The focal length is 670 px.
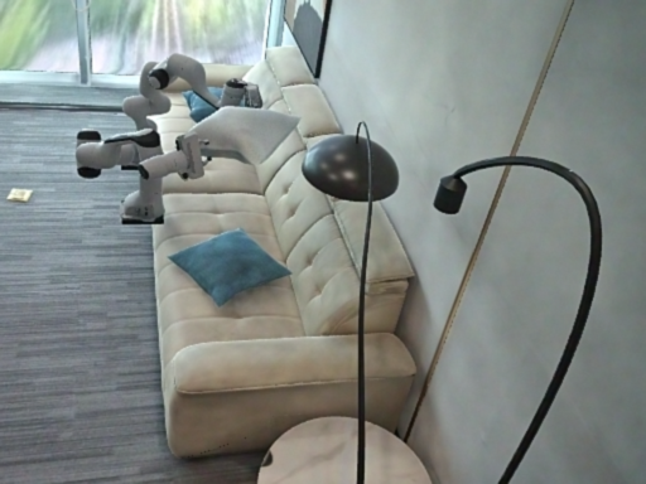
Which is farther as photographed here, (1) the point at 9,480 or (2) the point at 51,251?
(2) the point at 51,251

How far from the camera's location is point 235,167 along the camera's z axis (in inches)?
156.08

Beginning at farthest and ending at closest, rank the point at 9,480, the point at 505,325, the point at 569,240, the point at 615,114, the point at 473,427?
the point at 9,480 → the point at 473,427 → the point at 505,325 → the point at 569,240 → the point at 615,114

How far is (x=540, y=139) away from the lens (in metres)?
1.945

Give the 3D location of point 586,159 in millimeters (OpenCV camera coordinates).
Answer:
(687, -216, 1755)

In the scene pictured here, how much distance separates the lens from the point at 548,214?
1919 millimetres

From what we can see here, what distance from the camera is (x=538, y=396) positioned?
6.526 ft

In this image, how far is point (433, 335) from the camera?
2.667 m

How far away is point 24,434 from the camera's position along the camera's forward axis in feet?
9.203

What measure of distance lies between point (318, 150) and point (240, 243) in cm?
82.6

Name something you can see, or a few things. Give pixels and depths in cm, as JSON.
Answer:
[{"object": "blue cushion", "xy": [227, 259], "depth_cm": 307.3}, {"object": "black floor lamp", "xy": [371, 180], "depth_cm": 195.2}, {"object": "light grey cushion", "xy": [261, 135], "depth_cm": 281.6}]

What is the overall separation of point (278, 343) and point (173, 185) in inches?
55.11

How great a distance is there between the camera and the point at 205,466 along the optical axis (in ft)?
9.235

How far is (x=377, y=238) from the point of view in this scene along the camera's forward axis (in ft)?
9.585

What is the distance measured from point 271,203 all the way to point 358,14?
1084 millimetres

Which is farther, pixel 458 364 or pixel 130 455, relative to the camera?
pixel 130 455

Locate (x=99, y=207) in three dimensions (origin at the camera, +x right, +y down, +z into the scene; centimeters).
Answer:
(-136.5, -21.1, 409.7)

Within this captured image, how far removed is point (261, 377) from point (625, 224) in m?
1.469
